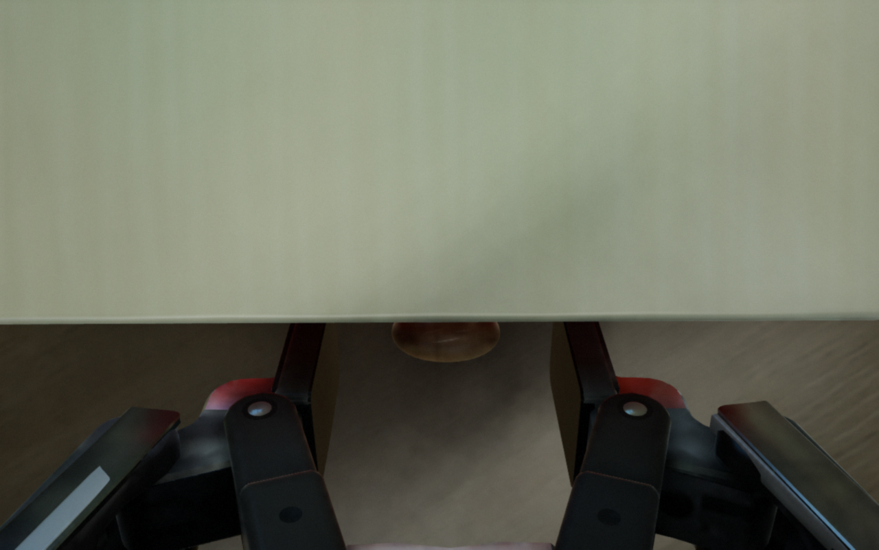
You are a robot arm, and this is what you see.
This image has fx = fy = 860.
With respect to the fingers, the point at (552,404) is located on the right.
To reach the point at (210,327), the hand has to go left.
The point at (457,419) sits 24.1 centimetres from the camera.
